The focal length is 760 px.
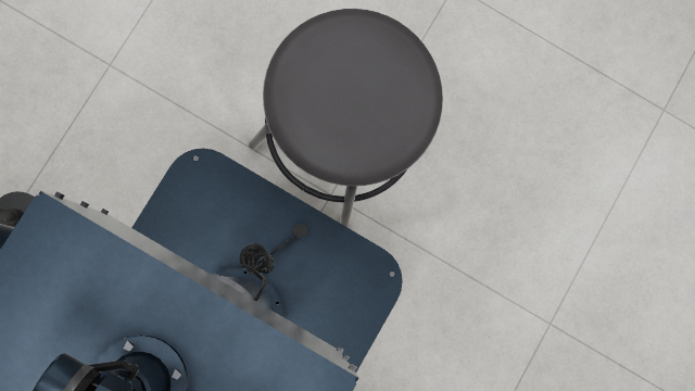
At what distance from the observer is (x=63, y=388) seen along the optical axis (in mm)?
421

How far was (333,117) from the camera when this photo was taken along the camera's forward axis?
1.343 m

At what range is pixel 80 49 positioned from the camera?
5.870 feet

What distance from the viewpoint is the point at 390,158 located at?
1.346 m

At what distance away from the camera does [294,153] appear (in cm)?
133.9

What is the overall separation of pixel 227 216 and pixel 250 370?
3.249ft

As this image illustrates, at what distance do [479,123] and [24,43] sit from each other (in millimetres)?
1087

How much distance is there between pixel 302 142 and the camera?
4.386ft

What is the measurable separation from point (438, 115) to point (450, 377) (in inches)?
27.55

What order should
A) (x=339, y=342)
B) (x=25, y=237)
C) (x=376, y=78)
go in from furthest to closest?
(x=339, y=342) → (x=376, y=78) → (x=25, y=237)

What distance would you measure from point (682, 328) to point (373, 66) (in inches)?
41.12

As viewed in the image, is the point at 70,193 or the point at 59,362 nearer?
the point at 59,362

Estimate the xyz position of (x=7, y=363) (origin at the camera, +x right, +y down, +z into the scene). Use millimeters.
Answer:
(-242, 119, 544)

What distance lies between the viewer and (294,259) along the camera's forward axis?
5.017ft

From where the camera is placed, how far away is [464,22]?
186.8 cm

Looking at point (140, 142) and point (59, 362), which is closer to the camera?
point (59, 362)

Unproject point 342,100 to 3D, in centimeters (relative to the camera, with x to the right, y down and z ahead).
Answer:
(-0.9, -16.7, 134.8)
